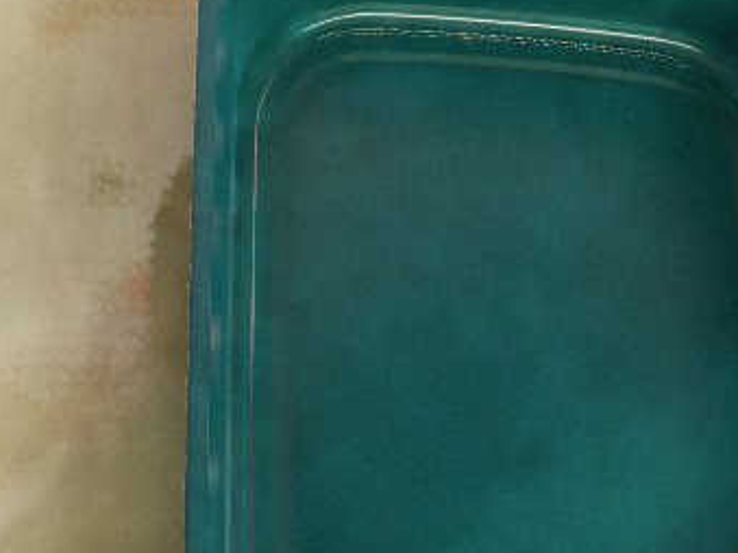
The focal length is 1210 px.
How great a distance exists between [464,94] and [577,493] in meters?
0.098

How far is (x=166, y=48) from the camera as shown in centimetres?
28.9

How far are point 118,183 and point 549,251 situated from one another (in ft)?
0.331

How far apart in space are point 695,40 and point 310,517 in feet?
0.510

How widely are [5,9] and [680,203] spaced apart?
16.7cm

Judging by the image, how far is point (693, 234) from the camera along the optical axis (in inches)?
11.74

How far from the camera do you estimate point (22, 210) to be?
26.6cm

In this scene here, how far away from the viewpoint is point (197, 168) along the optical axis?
205 mm

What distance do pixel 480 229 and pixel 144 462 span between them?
0.310ft

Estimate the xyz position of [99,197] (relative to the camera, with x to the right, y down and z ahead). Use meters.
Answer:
(-0.061, -0.018, 0.271)

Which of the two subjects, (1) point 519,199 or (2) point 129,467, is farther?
(1) point 519,199

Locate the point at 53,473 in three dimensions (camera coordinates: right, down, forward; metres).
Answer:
(-0.066, 0.041, 0.246)

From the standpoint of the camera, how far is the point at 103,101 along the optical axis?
0.918 feet

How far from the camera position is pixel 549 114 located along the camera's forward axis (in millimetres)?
301

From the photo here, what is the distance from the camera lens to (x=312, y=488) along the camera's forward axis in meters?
0.254

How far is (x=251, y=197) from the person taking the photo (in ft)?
0.896

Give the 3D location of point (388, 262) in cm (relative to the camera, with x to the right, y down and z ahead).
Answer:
(0.4, -0.3, 27.7)

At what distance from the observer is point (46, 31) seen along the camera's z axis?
28.3 centimetres
